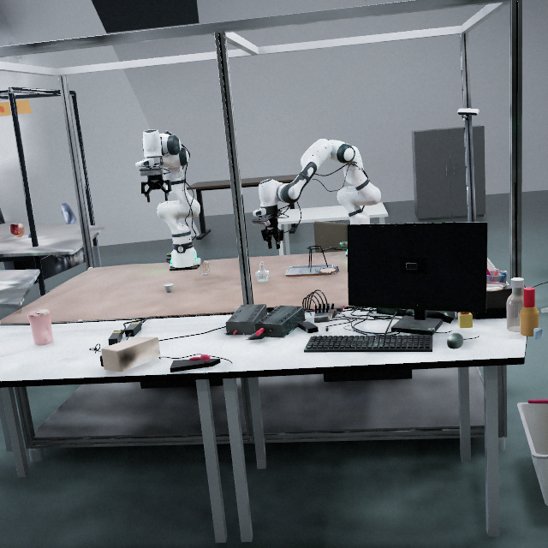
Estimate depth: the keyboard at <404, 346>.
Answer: Approximately 2.36m.
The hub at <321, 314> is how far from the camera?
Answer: Approximately 2.79m.
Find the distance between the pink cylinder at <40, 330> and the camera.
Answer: Approximately 2.78m.
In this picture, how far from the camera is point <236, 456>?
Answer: Approximately 2.48m.
